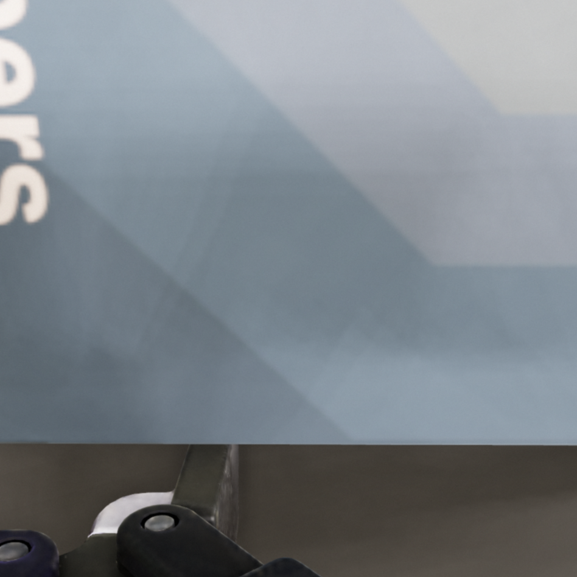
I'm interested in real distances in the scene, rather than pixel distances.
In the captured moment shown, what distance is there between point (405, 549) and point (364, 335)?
8.7cm

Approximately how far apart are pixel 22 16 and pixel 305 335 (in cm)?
5.4

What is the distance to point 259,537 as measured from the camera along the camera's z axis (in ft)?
0.574

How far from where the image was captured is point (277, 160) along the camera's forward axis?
10.0 centimetres

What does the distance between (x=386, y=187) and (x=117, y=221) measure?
35mm

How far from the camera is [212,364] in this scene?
0.361 feet

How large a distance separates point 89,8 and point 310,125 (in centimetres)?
3.0

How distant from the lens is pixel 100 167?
3.96 inches

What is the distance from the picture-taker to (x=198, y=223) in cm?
10.3

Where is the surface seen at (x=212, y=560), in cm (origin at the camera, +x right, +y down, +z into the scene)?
(-1.0, 3.4, 9.9)

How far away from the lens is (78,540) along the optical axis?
176 mm

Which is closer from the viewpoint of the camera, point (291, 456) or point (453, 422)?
point (453, 422)

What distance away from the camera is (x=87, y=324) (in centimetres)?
10.8

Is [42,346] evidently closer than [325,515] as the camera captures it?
Yes

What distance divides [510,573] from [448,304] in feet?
0.325

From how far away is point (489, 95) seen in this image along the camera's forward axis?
97mm

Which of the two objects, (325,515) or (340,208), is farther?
(325,515)

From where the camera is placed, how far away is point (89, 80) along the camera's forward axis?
9.7 centimetres

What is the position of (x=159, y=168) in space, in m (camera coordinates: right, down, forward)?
(-0.016, -0.015, 0.101)

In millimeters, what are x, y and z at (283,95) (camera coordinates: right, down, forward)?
(-1, -24, 97)
